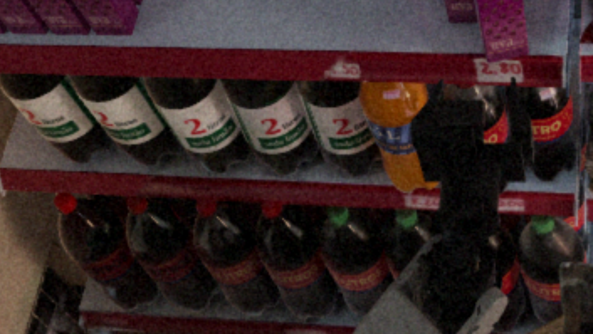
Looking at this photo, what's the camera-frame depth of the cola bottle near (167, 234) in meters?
~1.73m

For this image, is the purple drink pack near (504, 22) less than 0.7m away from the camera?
no

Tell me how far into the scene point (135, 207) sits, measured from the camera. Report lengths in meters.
~1.67m

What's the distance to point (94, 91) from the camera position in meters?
~1.48m

